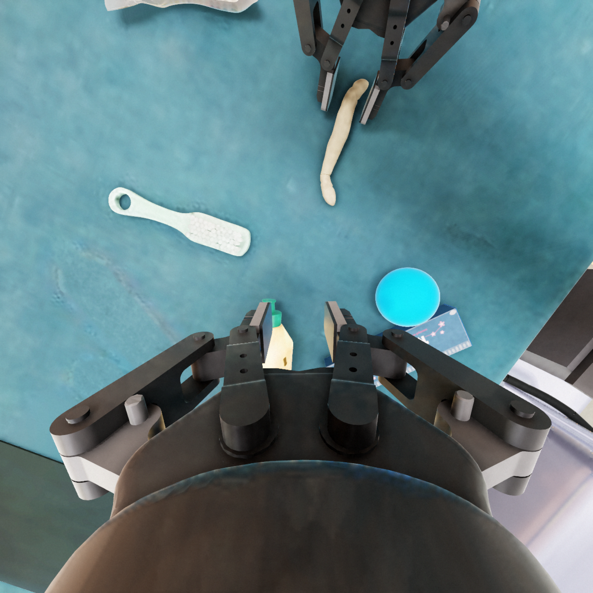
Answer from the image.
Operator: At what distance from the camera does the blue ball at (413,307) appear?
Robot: about 0.236 metres
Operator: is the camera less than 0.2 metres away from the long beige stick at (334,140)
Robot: no
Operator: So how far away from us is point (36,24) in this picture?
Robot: about 0.259 metres
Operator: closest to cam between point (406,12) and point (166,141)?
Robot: point (406,12)
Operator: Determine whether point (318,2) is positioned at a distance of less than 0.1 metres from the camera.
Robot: no
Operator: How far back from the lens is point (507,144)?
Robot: about 0.267 metres
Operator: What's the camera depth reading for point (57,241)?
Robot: about 0.296 metres
